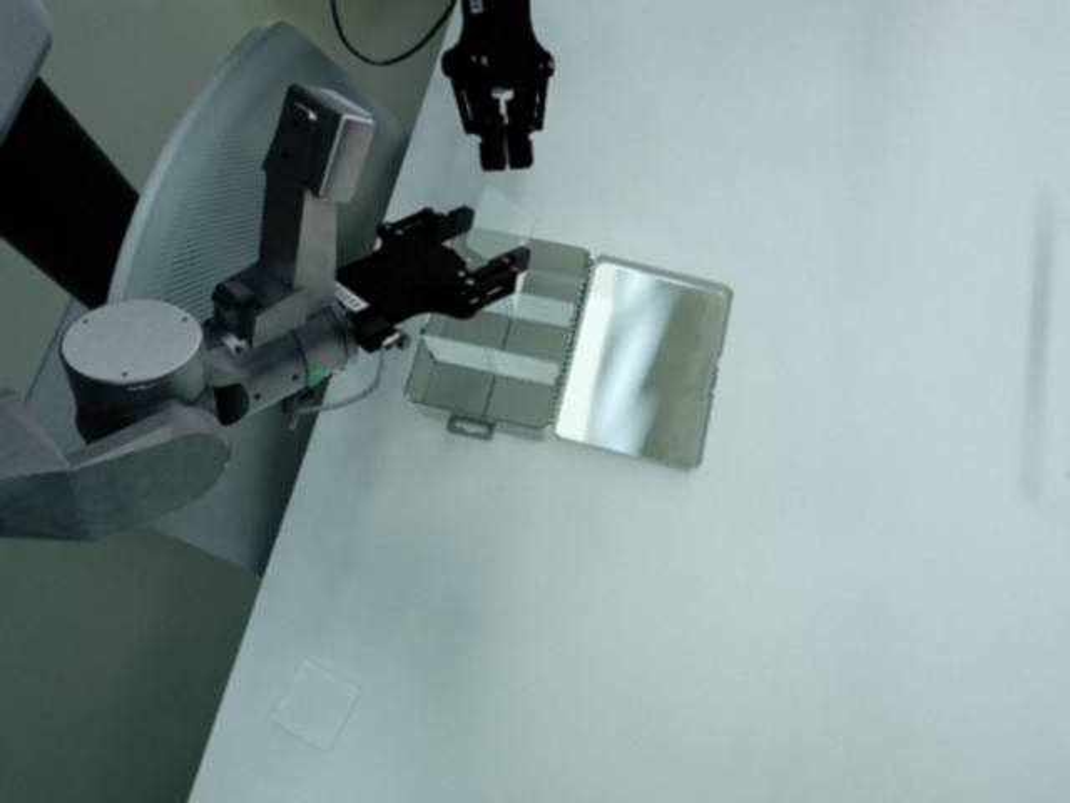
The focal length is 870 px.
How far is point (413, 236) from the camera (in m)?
0.588
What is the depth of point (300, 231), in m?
0.456
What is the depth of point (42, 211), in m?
0.794
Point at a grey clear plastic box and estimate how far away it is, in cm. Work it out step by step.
Position in the image: (659, 368)
Opposite edges: (421, 322), (717, 379)
Size in pixels = sqrt((717 - 421)^2 + (379 - 322)^2) = 301 px
Physical size ≈ 24.4 cm
Distance = focal length * physical size / size in pixels = 870 * 24.4 / 301 = 70.5 cm
